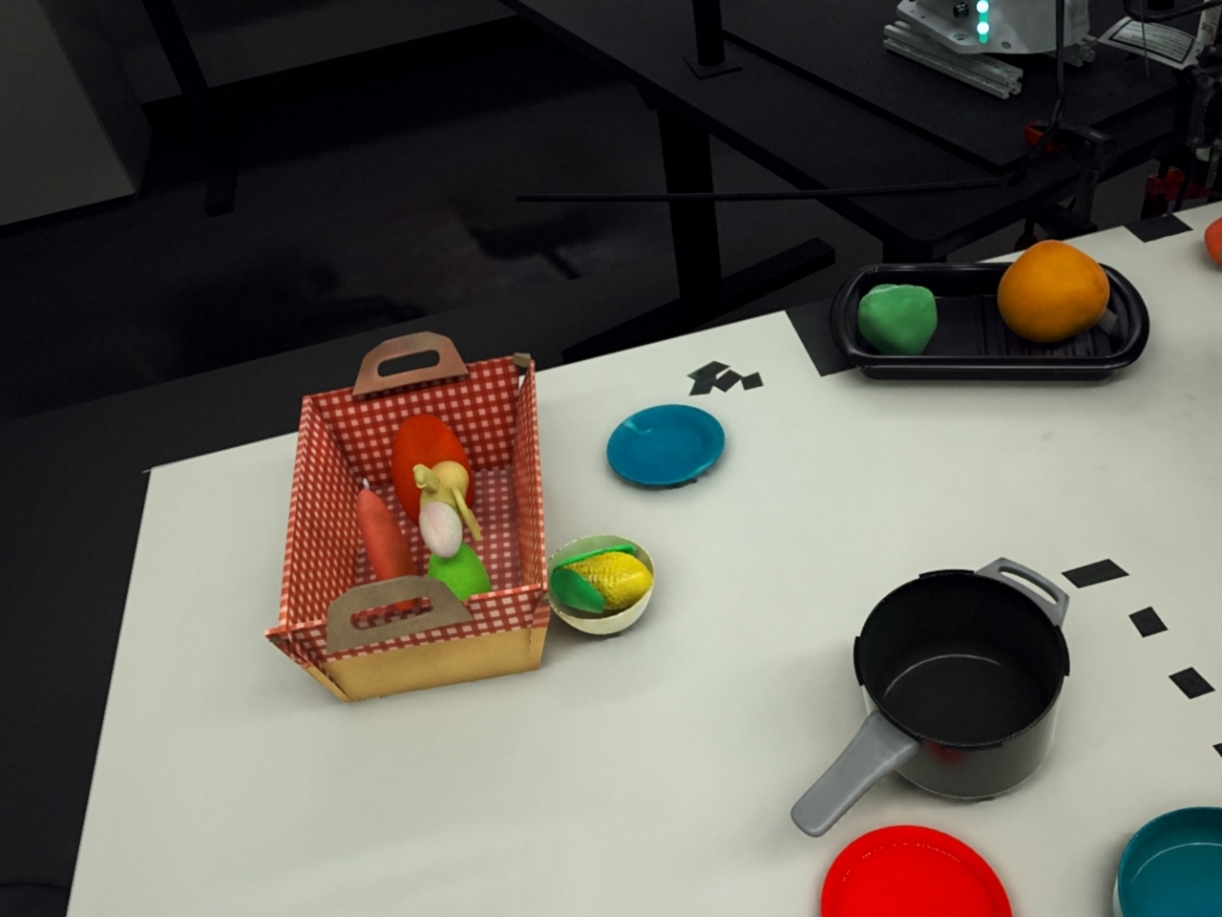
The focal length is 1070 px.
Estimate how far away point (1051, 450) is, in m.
0.83
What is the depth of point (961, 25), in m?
1.21
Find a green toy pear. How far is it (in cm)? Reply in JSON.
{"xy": [895, 323], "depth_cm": 90.0}
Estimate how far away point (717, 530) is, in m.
0.82
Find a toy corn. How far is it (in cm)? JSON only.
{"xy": [624, 585], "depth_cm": 73.7}
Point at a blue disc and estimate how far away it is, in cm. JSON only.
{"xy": [676, 447], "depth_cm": 89.3}
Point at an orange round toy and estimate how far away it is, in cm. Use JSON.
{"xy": [1067, 299], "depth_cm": 86.3}
